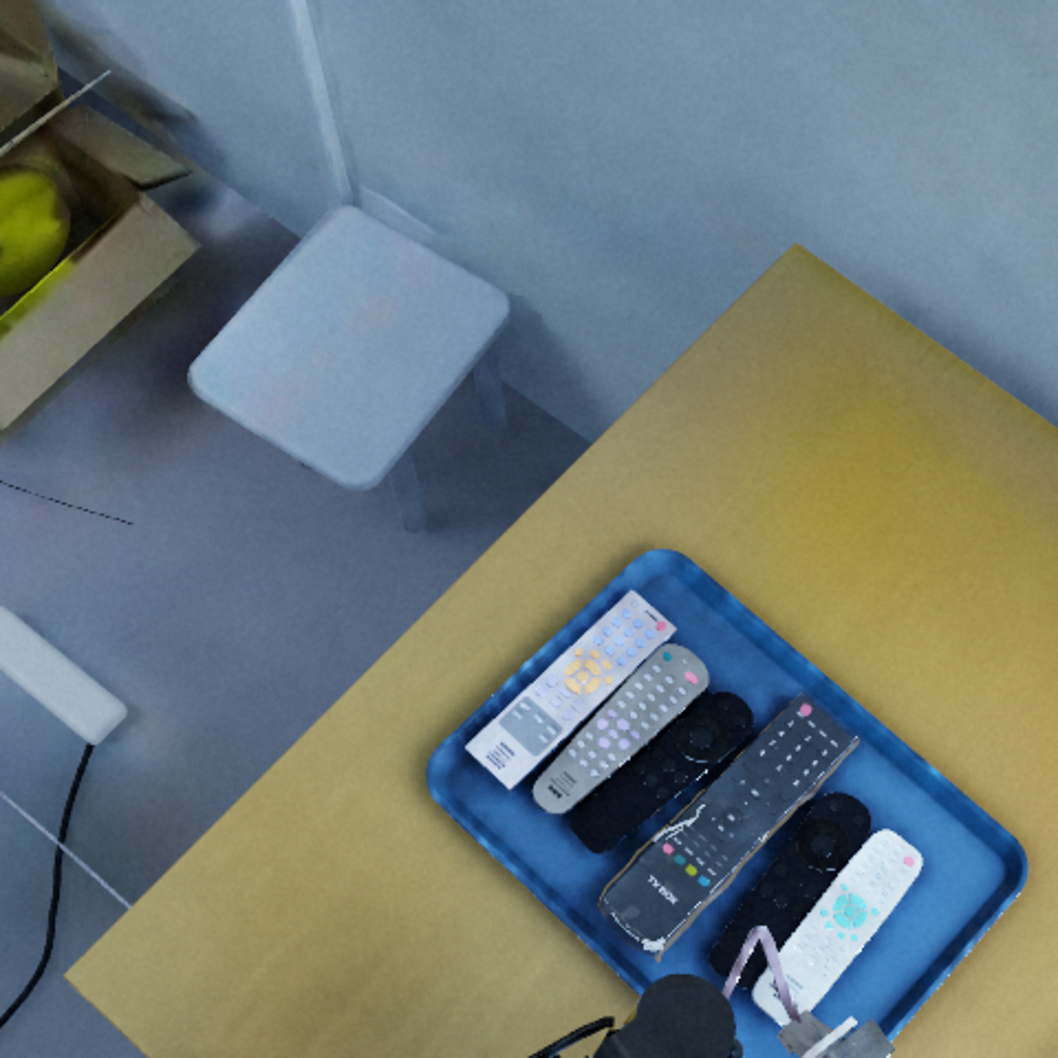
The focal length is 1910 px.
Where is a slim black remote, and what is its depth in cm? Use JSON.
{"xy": [792, 873], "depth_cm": 132.6}
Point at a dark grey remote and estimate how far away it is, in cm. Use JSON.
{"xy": [706, 834], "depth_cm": 132.6}
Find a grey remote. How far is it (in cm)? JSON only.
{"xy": [653, 710], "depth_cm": 136.9}
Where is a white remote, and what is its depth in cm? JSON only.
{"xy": [512, 748], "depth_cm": 135.2}
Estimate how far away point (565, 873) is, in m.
1.336
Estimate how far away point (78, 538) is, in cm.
225.7
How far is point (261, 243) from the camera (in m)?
2.446
